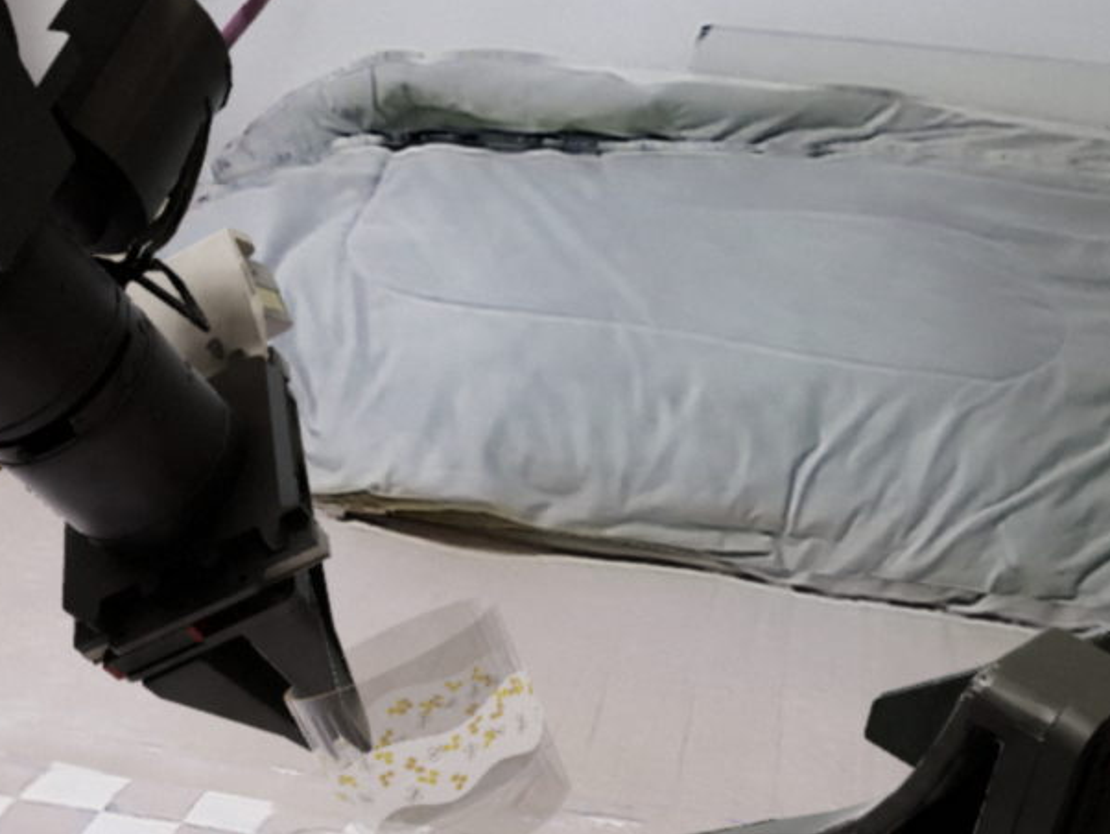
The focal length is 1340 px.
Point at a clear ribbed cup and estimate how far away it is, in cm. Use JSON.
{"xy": [467, 748], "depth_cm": 39.9}
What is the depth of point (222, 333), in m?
0.43
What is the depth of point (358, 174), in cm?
130.5
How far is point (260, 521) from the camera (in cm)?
37.5
